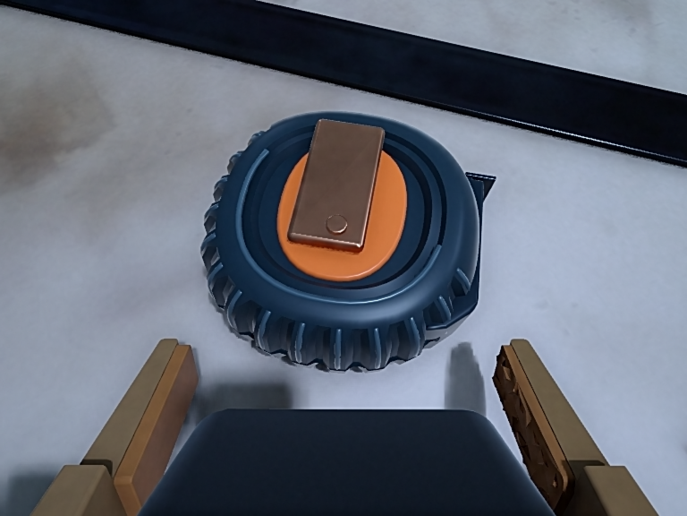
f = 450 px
### Could you work out the distance between the spot at x=602, y=290 and the long black ruler at x=439, y=84?
~3.6 in

### distance camera the spot at x=343, y=26
~7.1 in

### Camera distance of the spot at x=602, y=290?
~5.5 in

### Estimate the camera's range to the spot at x=581, y=501.
~2.9 in

### How far apart, point to point, are the spot at x=284, y=19 and the spot at x=581, y=501?
~7.3 in

